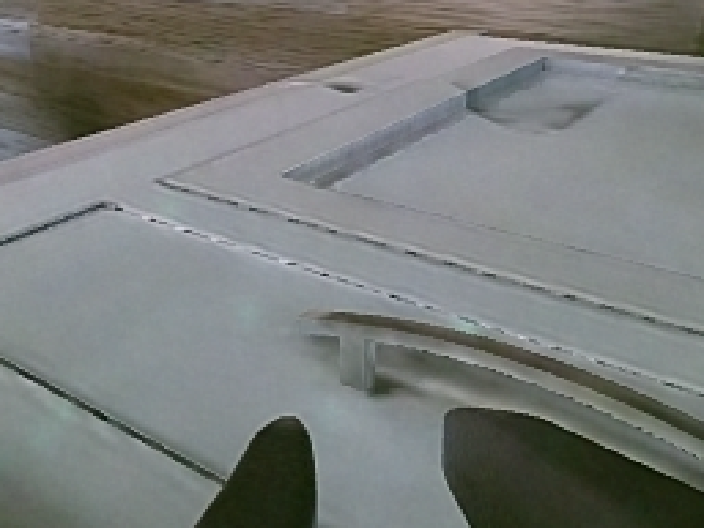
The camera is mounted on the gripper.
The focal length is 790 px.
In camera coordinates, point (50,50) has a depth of one hundred thirty-six centimetres.
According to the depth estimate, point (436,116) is sixty-one centimetres from the camera.
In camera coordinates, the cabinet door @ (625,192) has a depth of forty-eight centimetres.
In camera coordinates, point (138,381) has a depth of twenty-five centimetres.
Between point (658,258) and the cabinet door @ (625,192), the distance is nine centimetres.
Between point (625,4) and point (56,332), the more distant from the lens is point (625,4).
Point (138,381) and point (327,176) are twenty-five centimetres apart.
